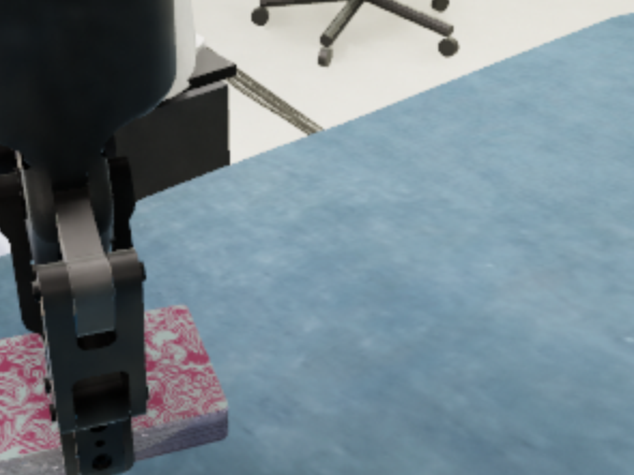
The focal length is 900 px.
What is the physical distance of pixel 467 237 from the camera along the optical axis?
53.7 cm

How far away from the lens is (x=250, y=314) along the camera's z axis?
0.471 meters

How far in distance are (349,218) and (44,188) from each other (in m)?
0.334

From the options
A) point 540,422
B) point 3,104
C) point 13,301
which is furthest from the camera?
point 13,301

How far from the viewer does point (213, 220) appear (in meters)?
0.541

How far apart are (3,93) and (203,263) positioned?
0.297 metres

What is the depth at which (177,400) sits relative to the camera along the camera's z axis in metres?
0.309

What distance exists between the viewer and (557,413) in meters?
0.425

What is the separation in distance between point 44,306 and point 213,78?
512 mm

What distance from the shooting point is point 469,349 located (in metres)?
0.457

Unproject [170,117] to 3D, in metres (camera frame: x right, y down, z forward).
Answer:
(-0.112, -0.092, 0.678)

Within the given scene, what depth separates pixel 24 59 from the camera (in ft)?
0.681

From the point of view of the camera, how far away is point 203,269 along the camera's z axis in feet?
1.641

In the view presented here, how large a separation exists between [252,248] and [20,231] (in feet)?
0.900

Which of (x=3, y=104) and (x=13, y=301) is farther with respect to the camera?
(x=13, y=301)

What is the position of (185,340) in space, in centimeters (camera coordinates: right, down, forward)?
(-4.9, 3.8, 33.5)

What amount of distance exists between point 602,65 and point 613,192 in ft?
0.675

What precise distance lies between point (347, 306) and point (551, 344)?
0.336 feet

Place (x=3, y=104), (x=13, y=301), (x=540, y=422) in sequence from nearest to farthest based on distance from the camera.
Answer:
1. (x=3, y=104)
2. (x=540, y=422)
3. (x=13, y=301)

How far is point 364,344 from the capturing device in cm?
45.6

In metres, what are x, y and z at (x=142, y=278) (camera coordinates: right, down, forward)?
(-0.043, 0.010, 0.221)
